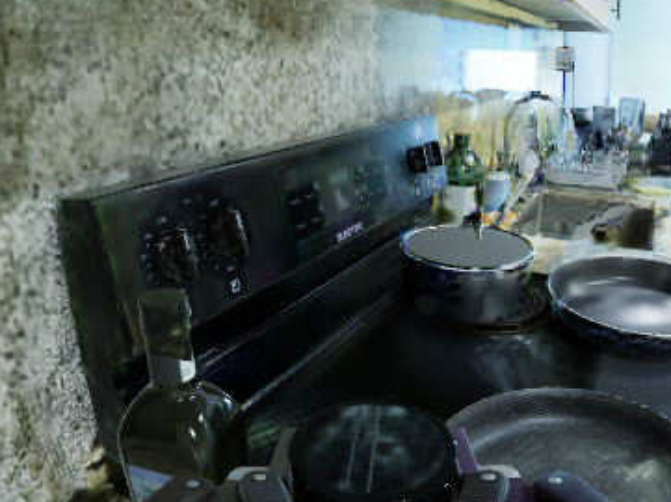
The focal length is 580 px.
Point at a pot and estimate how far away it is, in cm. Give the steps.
Position in the image: (450, 300)
Edges: (401, 280), (529, 292)
Span in the image = √((529 - 401)² + (292 - 280)²) = 129 px
Real span ≈ 20.1 cm
Depth = focal length × real span / span in the image = 580 × 20.1 / 129 = 90.4 cm
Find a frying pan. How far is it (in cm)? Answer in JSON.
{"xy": [608, 296], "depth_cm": 92.0}
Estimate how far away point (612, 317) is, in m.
0.84
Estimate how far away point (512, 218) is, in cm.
156.6
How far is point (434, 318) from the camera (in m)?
0.85
